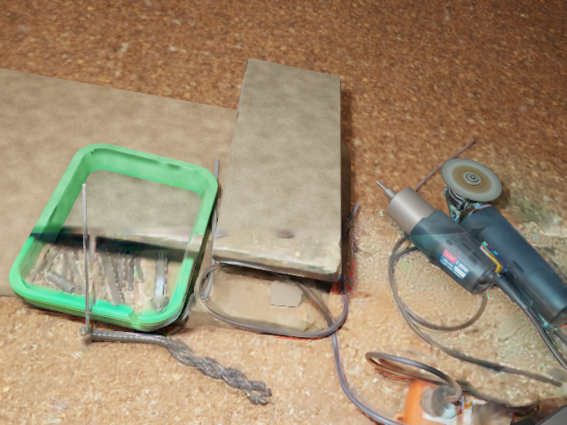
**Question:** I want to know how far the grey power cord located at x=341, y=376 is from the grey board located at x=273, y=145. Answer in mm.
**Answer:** 308 millimetres

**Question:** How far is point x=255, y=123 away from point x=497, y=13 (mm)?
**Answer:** Estimated: 929 millimetres.

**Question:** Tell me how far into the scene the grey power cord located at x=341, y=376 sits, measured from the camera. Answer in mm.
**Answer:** I'd estimate 761 millimetres.

